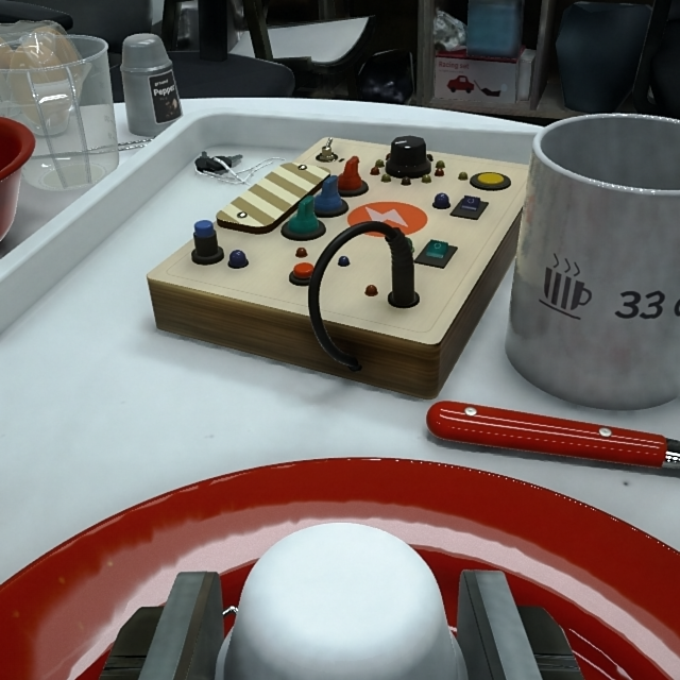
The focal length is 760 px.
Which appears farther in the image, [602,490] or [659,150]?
[659,150]

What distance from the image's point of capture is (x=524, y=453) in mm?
294

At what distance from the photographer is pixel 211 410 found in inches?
12.55

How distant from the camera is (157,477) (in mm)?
288

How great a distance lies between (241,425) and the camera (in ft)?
1.019

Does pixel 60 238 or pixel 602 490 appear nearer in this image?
pixel 602 490

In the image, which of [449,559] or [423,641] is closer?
[423,641]

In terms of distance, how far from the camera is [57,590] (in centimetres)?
22.2

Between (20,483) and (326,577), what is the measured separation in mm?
215

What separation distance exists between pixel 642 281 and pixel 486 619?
0.654 ft

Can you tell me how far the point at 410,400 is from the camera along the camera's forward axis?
321 millimetres

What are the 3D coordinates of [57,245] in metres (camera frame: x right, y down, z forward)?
(-0.149, -0.050, 0.404)

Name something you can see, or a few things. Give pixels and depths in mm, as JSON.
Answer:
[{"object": "grey shaker", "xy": [138, 53], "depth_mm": 570}, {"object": "keys", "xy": [206, 160], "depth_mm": 524}, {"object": "spoon", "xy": [508, 434], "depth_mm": 289}]

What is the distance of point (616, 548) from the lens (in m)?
0.230

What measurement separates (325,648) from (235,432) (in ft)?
0.694

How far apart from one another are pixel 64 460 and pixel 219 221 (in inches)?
5.92

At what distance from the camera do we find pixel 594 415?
0.310 metres

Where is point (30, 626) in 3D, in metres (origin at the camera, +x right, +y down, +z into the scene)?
(-0.087, 0.080, 0.214)
